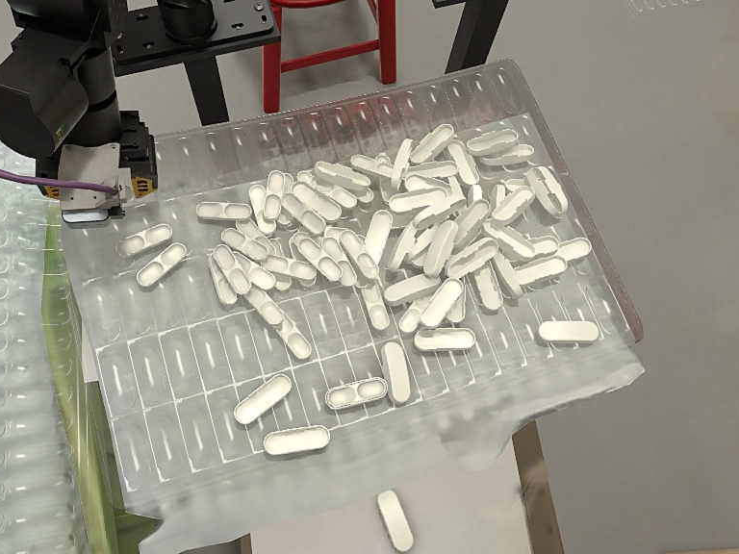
<question>How far from the camera would you say the white case at (399, 381) is?</question>
<answer>0.73 m</answer>
<question>How far from the camera would you say the white shell at (461, 157) is?</question>
<answer>0.83 m</answer>
<question>How far from the camera would you say the white insert at (239, 240) is?</question>
<answer>0.76 m</answer>
<question>How far from the camera would you say the spot at (173, 546) is?</question>
<answer>0.66 m</answer>
<question>How far from the camera would you say the spot at (662, 49) is?</question>
<answer>1.64 m</answer>
<question>How far from the camera would you say the spot at (704, 379) is?</question>
<answer>1.37 m</answer>
